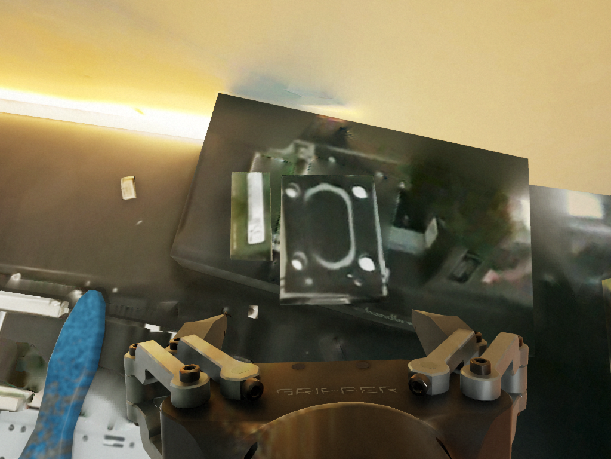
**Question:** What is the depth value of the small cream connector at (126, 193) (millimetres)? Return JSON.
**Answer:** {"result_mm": 351}

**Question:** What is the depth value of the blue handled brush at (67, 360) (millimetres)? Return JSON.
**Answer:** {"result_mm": 292}

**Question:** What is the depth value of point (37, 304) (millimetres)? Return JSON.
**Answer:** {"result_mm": 312}

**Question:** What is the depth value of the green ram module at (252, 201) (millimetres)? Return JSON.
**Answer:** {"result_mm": 308}

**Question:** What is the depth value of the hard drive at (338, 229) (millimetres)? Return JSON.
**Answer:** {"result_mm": 299}

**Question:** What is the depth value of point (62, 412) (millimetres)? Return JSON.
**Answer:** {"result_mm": 283}

